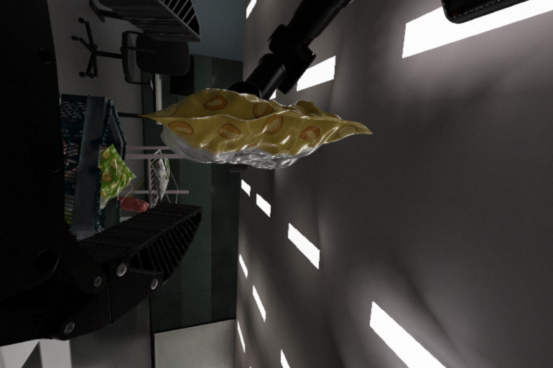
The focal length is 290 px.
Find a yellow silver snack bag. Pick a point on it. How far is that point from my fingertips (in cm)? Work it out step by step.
Where the fingertips would meet: at (199, 128), depth ≈ 19.0 cm
Yellow silver snack bag: at (249, 128), depth ≈ 23.6 cm
Forward = object depth - fingertip depth = 23.6 - 19.0 = 4.6 cm
Right of the fingertips ≈ 2.4 cm
Down from the fingertips ≈ -0.9 cm
Distance = √(forward² + right² + down²) = √(4.6² + 2.4² + (-0.9)²) = 5.3 cm
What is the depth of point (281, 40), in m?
0.769
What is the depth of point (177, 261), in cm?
15.1
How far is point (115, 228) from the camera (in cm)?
13.6
